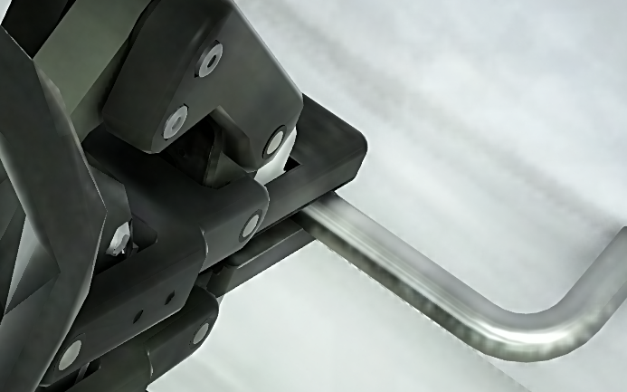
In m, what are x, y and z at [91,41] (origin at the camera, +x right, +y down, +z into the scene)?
(-0.029, -0.021, 0.463)

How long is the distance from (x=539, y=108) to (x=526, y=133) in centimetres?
1.0

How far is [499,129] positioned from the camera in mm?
557

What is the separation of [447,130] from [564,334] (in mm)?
46

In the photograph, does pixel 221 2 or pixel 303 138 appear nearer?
pixel 221 2

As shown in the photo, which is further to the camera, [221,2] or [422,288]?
[422,288]

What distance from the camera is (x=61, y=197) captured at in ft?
0.723

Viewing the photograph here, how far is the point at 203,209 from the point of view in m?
0.509

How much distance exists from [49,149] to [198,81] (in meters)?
0.252

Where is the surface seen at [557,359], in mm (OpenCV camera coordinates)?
(43, 29, 607)

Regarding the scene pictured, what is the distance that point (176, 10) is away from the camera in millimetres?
460

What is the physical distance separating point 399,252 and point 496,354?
22 millimetres

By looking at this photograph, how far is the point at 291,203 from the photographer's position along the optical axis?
0.542 meters

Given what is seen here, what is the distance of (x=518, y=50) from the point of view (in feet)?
1.747

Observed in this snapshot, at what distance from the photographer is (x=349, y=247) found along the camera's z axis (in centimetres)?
55.0

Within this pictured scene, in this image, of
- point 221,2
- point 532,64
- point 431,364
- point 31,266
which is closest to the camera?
point 31,266

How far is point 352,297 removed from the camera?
0.782 m

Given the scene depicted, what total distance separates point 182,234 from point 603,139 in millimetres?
74

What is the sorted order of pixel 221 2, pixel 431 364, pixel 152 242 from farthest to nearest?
pixel 431 364, pixel 152 242, pixel 221 2

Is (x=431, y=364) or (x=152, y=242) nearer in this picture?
(x=152, y=242)

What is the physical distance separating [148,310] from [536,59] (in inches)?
3.08

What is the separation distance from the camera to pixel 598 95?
52.6cm

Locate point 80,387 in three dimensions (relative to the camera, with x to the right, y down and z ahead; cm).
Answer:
(-3.3, 2.8, 50.2)
